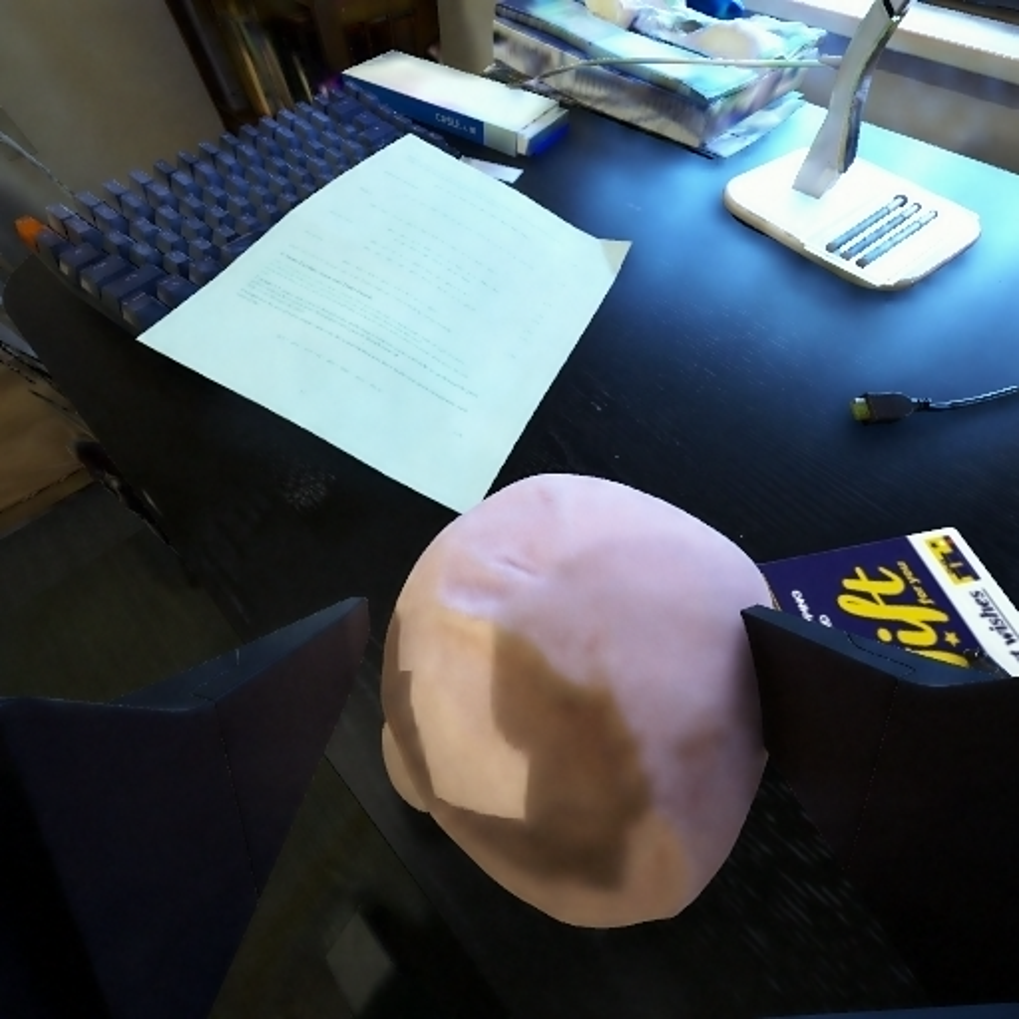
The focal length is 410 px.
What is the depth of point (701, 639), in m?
0.083
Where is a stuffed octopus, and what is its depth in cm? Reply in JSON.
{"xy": [629, 681], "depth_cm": 7.7}
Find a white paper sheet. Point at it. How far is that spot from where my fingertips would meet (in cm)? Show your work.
Where the fingertips would meet: pixel (532, 614), depth ≈ 11.0 cm
White paper sheet: pixel (450, 303), depth ≈ 28.8 cm
Ahead = object depth - fingertip depth = 28.8 - 11.0 = 17.8 cm
Right of the fingertips ≈ -4.8 cm
Down from the fingertips ≈ -17.3 cm
Straight-line distance = √(ahead² + right² + down²) = √(17.8² + (-4.8)² + (-17.3)²) = 25.3 cm
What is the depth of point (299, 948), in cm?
67.1
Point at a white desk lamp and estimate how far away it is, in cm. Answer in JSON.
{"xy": [797, 182], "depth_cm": 37.4}
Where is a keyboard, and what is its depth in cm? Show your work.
Location: (229, 188)
Edge pixels: (63, 284), (427, 129)
Size in the image = √((427 - 63)² + (284 - 129)²) = 396 px
Actual size ≈ 30.6 cm
Depth = focal length × actual size / size in the image = 410 × 30.6 / 396 = 31.7 cm
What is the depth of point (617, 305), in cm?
31.6
